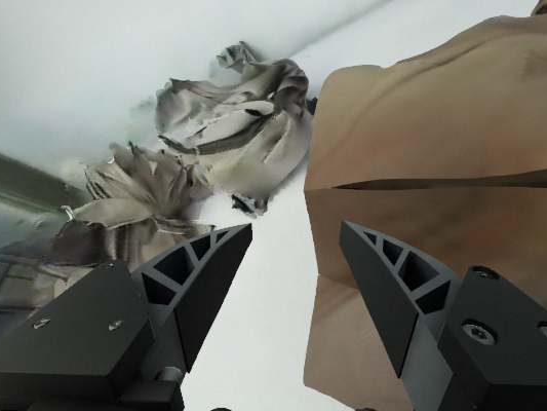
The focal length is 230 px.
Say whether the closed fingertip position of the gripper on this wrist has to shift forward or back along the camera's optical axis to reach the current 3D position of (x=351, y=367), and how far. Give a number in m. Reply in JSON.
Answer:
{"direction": "forward", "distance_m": 0.087}

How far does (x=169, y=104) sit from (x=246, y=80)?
0.255m

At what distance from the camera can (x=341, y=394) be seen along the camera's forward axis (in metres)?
0.230

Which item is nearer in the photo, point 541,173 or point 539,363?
point 539,363

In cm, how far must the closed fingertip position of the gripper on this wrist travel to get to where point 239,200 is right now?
59.3

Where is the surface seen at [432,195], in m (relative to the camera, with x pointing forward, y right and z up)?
(0.157, 0.116, 0.007)

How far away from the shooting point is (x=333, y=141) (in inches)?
9.13

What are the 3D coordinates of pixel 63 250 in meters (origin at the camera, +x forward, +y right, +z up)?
(0.582, -0.497, -0.106)

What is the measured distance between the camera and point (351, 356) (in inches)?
8.35

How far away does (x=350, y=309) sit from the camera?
223 mm

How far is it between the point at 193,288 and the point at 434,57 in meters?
0.291

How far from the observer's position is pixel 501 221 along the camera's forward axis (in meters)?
0.134

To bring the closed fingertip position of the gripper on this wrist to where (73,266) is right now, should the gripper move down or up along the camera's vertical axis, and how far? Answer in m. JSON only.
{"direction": "down", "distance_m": 0.135}

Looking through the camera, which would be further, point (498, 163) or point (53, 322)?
point (498, 163)

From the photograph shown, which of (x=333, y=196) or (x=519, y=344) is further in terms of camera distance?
(x=333, y=196)

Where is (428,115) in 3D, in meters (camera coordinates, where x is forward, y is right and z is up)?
(0.176, 0.126, 0.073)

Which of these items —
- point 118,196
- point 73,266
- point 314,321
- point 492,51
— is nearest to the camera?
point 492,51

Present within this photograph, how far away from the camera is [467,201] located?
0.147m

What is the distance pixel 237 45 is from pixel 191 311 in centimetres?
107.8

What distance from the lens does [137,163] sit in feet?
2.359

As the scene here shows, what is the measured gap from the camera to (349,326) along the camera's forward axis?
0.220 m

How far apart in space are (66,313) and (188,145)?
782 millimetres

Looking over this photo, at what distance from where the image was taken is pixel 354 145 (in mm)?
207

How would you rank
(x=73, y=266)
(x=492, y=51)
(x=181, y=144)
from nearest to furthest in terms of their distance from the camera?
(x=492, y=51) → (x=73, y=266) → (x=181, y=144)

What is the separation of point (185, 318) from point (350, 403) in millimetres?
251

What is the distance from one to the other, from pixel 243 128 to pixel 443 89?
438 millimetres

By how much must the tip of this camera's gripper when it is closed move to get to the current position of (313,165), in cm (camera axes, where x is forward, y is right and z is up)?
(12.5, 3.3, 5.9)
